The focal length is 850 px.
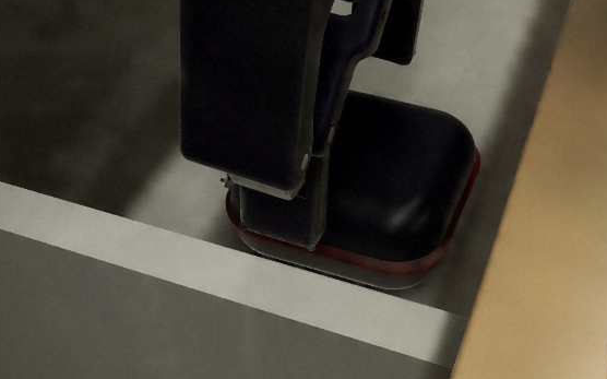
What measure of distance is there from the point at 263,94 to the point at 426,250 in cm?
10.5

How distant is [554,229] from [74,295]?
4.24 inches

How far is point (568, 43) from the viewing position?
156mm

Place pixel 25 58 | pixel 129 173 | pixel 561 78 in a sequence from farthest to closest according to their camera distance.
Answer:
pixel 25 58, pixel 129 173, pixel 561 78

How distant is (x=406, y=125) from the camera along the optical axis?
11.10 inches

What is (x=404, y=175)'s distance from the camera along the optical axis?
263 millimetres

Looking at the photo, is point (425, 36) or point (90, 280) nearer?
point (90, 280)

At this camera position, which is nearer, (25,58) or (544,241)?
(544,241)

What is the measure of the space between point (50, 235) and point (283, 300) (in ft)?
0.171

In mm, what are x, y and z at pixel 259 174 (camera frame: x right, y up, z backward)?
(-9, 3, -182)

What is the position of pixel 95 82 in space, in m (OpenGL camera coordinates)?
(-0.087, 0.045, -0.355)

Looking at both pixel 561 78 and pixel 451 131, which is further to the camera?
pixel 451 131

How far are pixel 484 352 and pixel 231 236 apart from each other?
0.188 m

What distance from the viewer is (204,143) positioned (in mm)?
183

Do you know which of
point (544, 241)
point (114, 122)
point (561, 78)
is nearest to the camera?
point (544, 241)

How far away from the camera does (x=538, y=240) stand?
0.398 ft

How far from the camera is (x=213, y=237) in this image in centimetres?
29.0

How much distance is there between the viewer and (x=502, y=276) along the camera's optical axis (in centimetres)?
11.7

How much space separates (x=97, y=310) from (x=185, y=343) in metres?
0.021

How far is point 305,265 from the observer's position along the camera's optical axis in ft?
0.901

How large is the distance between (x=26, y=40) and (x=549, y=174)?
11.90 inches

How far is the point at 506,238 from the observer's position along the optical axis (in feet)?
0.400

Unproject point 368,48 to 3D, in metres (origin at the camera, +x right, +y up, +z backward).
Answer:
(0.015, 0.033, -0.195)
